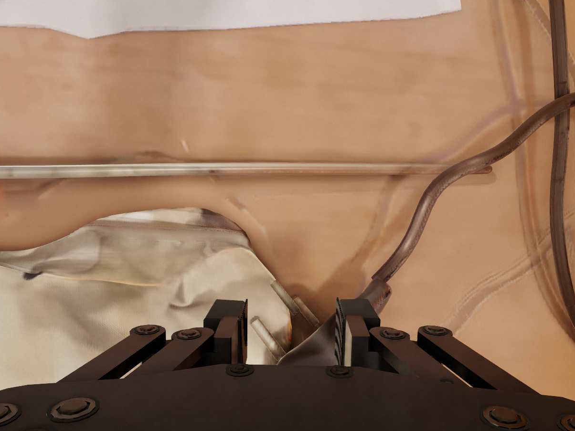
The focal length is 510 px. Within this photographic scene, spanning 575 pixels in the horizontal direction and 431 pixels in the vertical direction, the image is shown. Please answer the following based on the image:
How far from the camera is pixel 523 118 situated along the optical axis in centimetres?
26.6

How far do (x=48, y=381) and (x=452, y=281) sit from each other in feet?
0.628

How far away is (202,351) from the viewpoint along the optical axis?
0.105m

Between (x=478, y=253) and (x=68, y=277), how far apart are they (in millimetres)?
196

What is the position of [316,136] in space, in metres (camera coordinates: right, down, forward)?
(0.014, -0.039, 0.249)

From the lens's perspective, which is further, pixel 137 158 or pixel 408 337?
pixel 137 158

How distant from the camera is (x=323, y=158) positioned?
24.8cm

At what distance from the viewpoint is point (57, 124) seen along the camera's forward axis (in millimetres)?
232

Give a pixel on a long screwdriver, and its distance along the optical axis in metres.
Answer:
[8,173], 0.211 metres

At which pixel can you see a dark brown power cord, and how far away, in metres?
(561, 107), 0.216 metres

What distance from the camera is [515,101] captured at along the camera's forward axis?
26.6 centimetres

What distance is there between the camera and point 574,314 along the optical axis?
0.791 feet

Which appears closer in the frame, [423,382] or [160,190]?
[423,382]

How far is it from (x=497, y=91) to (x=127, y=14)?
18.9 centimetres

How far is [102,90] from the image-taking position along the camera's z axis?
236mm

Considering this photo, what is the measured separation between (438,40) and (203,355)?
21.8 centimetres

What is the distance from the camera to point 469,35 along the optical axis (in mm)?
265

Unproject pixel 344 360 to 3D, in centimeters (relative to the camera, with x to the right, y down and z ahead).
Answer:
(1.4, 3.5, 12.1)

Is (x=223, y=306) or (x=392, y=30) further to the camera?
(x=392, y=30)
